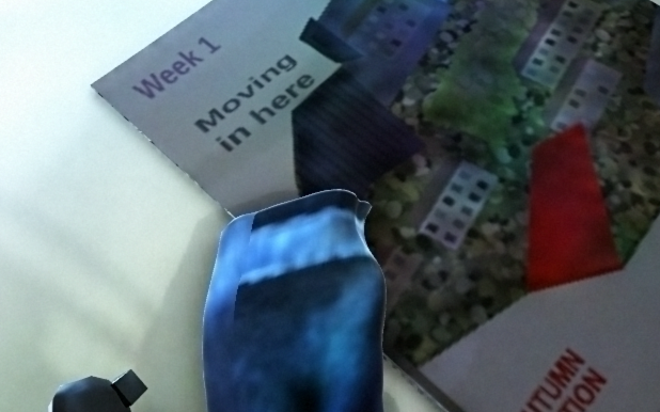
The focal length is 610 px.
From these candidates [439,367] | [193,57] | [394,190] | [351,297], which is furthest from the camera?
[193,57]

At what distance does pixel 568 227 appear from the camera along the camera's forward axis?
242 millimetres

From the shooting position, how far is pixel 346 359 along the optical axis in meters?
0.177

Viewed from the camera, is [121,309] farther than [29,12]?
No

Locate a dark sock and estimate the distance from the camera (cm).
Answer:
(307, 289), 19.0 cm

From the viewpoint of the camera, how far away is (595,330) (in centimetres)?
22.3

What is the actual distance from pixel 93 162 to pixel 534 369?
0.188 metres

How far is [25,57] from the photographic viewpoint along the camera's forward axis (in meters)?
0.274

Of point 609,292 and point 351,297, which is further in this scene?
point 609,292

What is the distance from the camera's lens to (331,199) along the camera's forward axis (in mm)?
216

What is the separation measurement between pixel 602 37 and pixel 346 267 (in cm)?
18.0

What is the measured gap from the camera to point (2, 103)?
262 millimetres

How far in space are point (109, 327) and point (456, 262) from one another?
0.429 ft

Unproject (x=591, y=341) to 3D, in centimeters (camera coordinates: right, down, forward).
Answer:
(9.2, 4.8, 22.1)

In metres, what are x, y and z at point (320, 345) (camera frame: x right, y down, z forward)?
(-0.003, 0.040, 0.176)

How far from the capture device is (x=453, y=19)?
0.290 meters

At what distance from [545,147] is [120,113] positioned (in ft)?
0.593

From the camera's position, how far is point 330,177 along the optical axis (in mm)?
248
